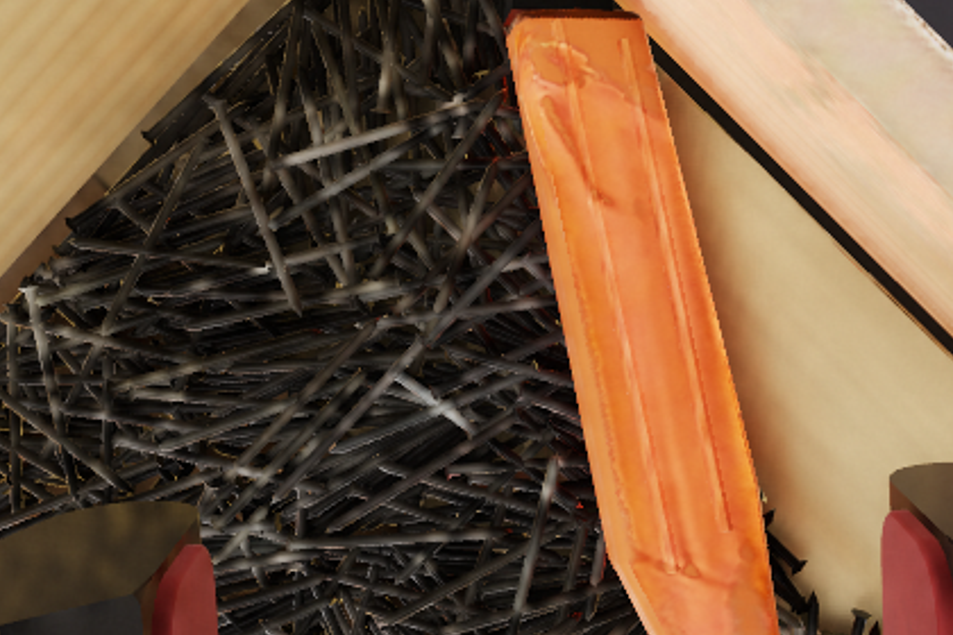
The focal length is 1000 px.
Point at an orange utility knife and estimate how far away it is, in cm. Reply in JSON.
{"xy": [686, 599], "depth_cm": 19.6}
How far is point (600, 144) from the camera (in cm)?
19.9
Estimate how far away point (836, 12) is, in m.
0.14
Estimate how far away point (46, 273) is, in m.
0.22
